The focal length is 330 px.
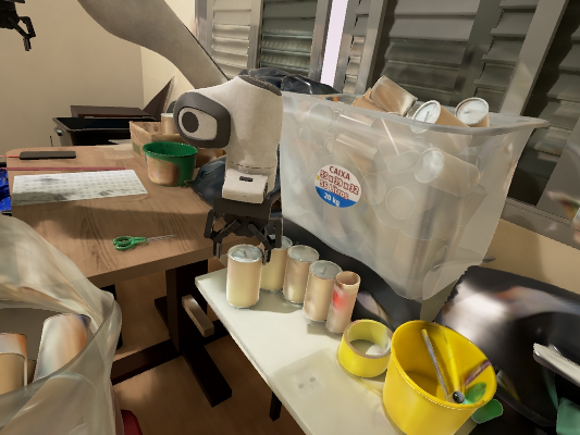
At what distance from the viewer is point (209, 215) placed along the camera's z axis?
1.996 ft

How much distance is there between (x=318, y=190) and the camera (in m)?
0.733

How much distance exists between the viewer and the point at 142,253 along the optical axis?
0.696 metres

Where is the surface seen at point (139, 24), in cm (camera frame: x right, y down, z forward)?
(-23.8, -30.8, 53.5)

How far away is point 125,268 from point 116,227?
171mm

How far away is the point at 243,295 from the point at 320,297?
0.155 metres

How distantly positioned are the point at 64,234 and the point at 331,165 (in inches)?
23.20

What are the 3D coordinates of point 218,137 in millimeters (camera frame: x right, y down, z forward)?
(-112, -125, 517)

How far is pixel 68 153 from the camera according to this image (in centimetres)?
116.2

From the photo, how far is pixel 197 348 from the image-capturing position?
138.9 centimetres

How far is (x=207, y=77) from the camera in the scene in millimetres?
618

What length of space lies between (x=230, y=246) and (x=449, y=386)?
0.528 meters

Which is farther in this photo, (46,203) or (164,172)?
(164,172)

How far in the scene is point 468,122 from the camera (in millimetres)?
655

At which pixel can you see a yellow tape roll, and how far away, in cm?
[358,328], 61.2 cm

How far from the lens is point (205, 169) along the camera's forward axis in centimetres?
102.4

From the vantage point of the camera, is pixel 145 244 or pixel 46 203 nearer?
pixel 145 244

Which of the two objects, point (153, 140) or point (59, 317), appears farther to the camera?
point (153, 140)
